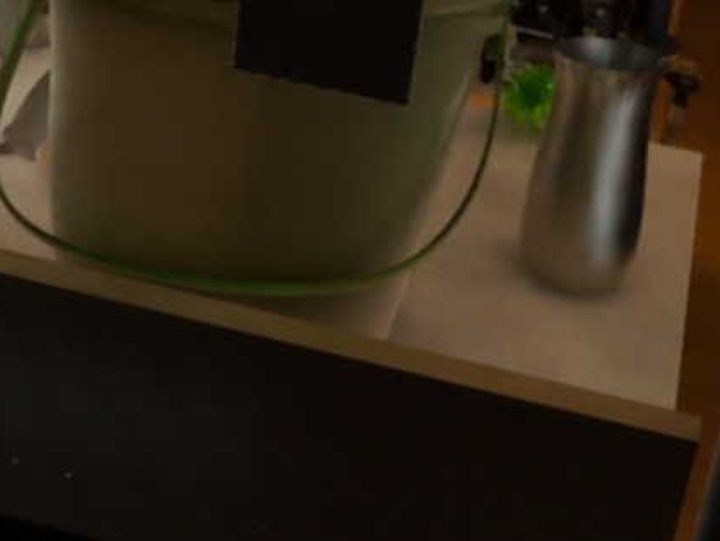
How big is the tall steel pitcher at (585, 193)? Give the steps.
Physical span ≈ 17.6 cm
Edges: (568, 289), (614, 39)
Span in the image = √((614 - 568)² + (289 - 39)²) = 254 px
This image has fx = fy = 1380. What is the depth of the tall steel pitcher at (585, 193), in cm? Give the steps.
Distance from the camera = focal length · physical span / span in the image = 1380 · 17.6 / 254 = 95.6 cm
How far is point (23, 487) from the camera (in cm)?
69.1
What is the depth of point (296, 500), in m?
0.66
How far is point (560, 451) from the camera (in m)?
0.62
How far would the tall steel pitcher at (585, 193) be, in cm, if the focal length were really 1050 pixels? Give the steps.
Distance from the camera = focal length · physical span / span in the image = 1050 · 17.6 / 254 = 72.8 cm
